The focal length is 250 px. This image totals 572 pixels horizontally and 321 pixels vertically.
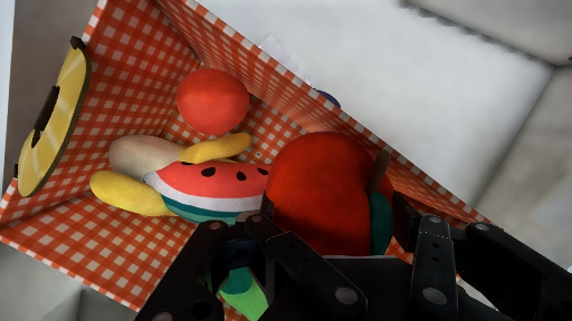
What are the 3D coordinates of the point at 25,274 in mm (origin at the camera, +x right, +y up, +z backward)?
(-202, -89, -196)

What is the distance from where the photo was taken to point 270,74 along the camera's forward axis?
14.0 centimetres

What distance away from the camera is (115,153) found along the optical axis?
0.180 m

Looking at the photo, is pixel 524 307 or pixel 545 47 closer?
pixel 524 307

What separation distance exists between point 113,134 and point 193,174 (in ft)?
0.213

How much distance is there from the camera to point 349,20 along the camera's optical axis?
21.7 cm

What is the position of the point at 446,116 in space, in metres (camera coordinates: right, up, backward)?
(0.151, 0.042, -0.239)

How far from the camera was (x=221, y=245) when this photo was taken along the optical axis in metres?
0.110

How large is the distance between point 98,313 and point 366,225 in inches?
13.45

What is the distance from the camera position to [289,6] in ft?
0.700

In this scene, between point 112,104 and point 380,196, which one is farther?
point 112,104

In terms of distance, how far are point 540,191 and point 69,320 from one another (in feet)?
1.581

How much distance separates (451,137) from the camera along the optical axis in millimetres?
244

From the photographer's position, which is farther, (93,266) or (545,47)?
(545,47)

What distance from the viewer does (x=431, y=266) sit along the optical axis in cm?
8.3

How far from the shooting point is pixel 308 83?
0.228 metres

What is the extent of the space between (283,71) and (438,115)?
0.590 feet
